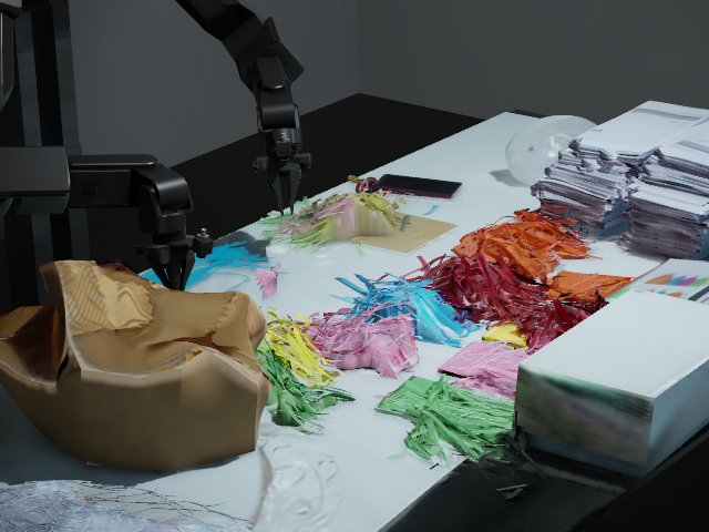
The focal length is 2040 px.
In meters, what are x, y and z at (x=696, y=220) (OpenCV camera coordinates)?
(0.598, -0.080, 3.581)

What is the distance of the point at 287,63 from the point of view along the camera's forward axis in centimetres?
382.3

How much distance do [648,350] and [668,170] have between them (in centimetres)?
70.9

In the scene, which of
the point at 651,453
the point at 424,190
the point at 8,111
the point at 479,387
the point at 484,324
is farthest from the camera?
the point at 424,190

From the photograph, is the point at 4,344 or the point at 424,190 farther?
the point at 424,190

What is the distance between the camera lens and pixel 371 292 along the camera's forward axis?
353.8 centimetres

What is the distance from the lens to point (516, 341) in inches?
129.28

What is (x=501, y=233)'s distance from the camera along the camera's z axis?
3.717 m

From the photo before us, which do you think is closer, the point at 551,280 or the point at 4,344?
the point at 4,344

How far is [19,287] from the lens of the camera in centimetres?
380.2

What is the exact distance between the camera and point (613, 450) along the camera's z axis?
2.893 meters

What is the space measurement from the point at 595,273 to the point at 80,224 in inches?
38.24

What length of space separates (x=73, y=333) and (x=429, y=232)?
39.88 inches

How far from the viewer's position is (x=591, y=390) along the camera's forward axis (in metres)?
2.882

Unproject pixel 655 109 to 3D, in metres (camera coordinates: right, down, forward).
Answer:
(0.579, -0.302, 3.939)

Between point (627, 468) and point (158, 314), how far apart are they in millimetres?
724

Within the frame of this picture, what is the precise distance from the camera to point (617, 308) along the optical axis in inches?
123.09
